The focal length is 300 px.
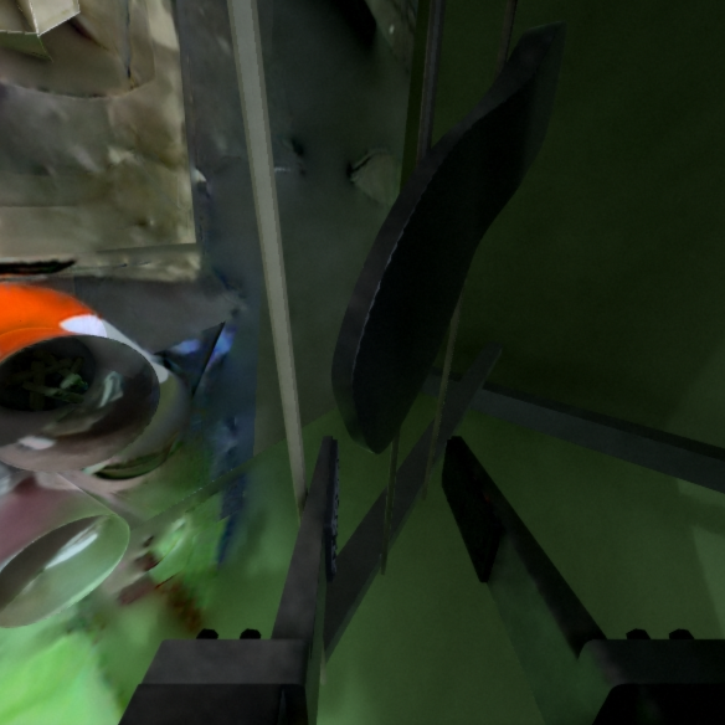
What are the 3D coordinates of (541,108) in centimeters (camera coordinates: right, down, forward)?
(10.1, -14.4, 18.1)

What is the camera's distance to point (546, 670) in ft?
0.21

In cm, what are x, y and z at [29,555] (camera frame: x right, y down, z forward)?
(-23.7, 13.8, 20.2)

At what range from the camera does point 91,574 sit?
0.658ft

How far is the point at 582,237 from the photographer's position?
60.9 centimetres

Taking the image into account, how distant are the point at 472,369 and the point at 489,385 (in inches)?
1.88

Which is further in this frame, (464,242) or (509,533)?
(464,242)

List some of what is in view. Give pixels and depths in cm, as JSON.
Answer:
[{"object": "cup", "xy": [31, 534], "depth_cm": 16.2}]

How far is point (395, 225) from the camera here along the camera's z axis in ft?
0.33

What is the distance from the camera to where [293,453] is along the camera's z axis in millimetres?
97

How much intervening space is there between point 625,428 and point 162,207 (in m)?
0.61

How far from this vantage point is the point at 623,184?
21.81 inches

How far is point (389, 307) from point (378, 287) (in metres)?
0.01

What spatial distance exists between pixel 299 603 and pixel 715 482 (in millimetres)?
585

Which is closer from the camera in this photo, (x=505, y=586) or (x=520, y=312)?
(x=505, y=586)

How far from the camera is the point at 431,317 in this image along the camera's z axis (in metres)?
0.14

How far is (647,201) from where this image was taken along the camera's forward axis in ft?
1.79

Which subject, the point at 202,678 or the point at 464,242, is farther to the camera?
the point at 464,242
